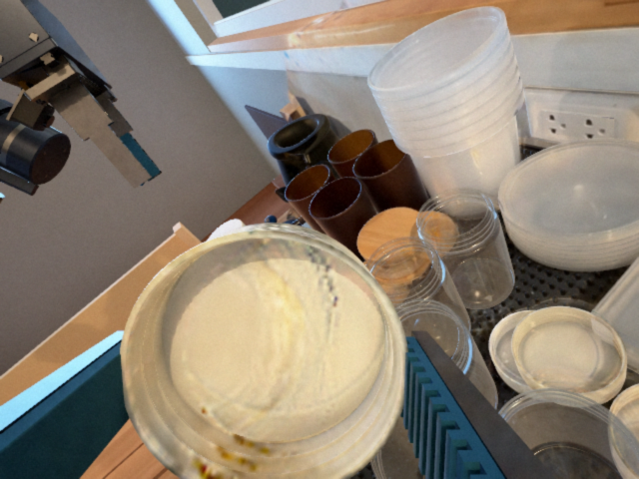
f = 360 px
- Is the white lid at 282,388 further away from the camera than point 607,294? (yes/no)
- no
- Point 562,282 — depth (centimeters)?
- 30.4 centimeters
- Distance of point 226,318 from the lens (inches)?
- 3.6 inches
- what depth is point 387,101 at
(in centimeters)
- 31.1 centimeters
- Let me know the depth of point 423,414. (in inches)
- 2.4 inches
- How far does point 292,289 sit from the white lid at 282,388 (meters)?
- 0.027 meters
